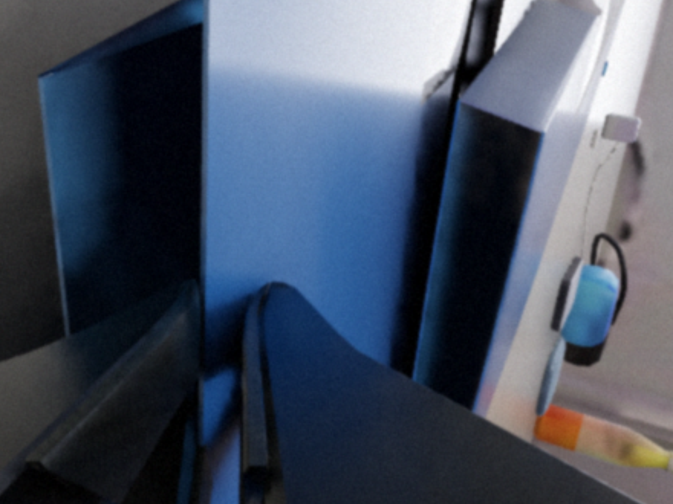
> Need the closer of the blue folder at pixel (502, 176) and the flat square box at pixel (565, 300) to the camera.
The blue folder is the nearer one.
> Roughly how far is the pale blue slab at pixel (554, 365) from the small grey block at pixel (627, 132) in the actual scene (inches)?
13.5 inches
> Is the gap between the camera and the small grey block at pixel (627, 132) smaller than 90 inches? (Y/N)
Y
> farther from camera: the pale blue slab at pixel (554, 365) than the point at (2, 194)? (Y/N)
Y
> depth from camera for the point at (355, 22)
I need it in inches.
Somewhere near 4.2 inches.
> i need the depth for the point at (132, 249)
I need it in inches.
Somewhere near 3.9 inches.
> Estimate how far from the lens the point at (97, 118) is. I need it in inches.
The depth is 3.4 inches.
